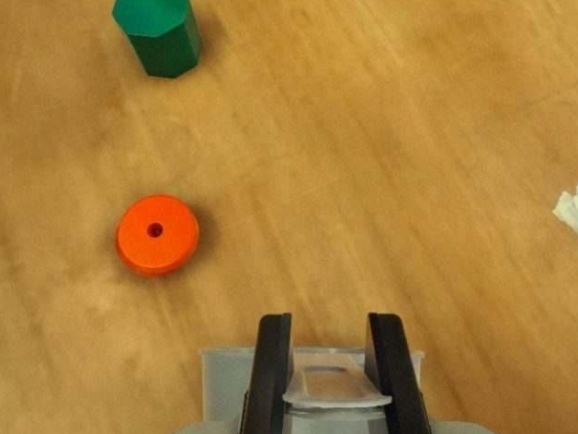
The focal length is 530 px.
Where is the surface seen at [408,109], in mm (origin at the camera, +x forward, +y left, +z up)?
(290, -66, 60)

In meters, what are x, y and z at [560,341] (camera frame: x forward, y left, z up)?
(0.249, -0.129, -0.059)

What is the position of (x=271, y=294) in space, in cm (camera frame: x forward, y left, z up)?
(26.1, 0.8, -3.8)

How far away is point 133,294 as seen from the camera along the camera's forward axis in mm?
264

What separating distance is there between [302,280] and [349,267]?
24mm

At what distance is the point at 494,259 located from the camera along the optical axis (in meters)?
0.262

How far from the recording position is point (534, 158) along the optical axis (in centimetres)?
27.8

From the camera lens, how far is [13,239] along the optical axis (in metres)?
0.276

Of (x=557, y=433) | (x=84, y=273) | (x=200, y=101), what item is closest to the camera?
(x=557, y=433)

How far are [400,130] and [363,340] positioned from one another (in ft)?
0.375

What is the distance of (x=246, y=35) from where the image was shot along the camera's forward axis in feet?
1.016

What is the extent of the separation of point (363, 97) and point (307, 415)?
0.233 m

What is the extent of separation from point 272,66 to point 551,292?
19.1cm

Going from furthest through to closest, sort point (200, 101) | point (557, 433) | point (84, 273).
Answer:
point (200, 101)
point (84, 273)
point (557, 433)

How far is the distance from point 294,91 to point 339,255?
0.097 meters

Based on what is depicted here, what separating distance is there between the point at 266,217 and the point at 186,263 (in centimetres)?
4.6

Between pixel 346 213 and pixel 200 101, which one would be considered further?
pixel 200 101

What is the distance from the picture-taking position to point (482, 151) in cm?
28.1

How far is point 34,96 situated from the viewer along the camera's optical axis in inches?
11.88

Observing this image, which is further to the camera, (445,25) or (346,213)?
(445,25)

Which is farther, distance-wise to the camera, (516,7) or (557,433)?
(516,7)

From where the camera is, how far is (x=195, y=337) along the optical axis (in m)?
0.257

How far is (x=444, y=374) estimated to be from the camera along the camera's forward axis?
24.6 cm
